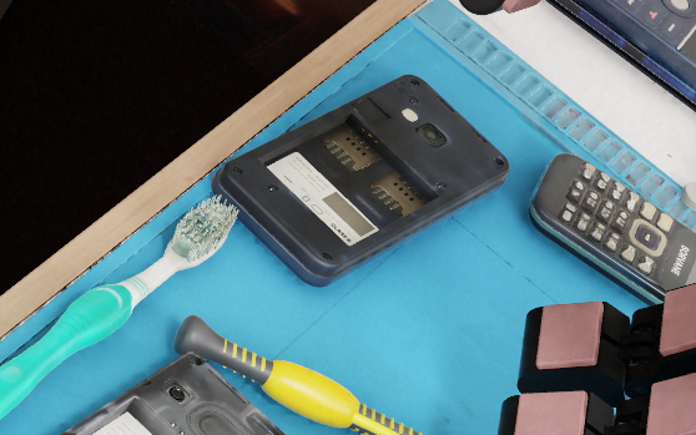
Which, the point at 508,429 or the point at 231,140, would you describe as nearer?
the point at 508,429

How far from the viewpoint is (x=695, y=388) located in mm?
1157

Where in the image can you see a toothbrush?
(75, 334)

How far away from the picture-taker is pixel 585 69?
4.728 feet

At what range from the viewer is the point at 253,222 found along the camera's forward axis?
125.6 centimetres

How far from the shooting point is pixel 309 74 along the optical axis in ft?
4.42

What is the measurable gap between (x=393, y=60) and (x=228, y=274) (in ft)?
0.54

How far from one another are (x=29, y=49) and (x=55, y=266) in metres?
0.50

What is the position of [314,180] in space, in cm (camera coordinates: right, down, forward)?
(-1.1, -1.2, 128.8)

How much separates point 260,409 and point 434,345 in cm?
9.0

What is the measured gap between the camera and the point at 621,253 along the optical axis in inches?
52.74

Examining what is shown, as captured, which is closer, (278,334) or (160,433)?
(160,433)

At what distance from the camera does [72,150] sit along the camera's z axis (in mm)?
1701

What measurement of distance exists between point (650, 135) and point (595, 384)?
0.26 meters

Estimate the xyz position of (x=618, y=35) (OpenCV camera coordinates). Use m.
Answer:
(0.100, -0.067, 1.453)

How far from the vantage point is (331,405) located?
119.9 cm

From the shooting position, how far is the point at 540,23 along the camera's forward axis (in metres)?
1.45

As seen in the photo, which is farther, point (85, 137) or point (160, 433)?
point (85, 137)
